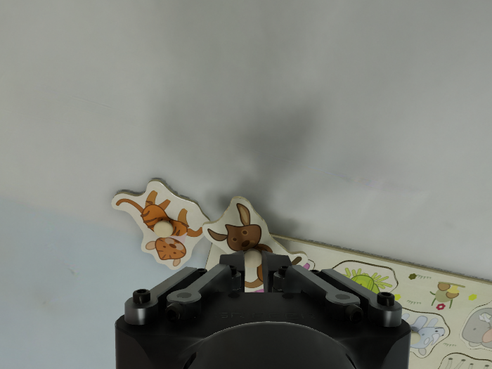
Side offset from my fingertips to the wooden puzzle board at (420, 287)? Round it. 5 in right.
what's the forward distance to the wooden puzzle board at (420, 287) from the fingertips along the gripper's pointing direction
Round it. About 2 in.
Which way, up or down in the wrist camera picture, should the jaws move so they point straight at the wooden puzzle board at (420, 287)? Down.
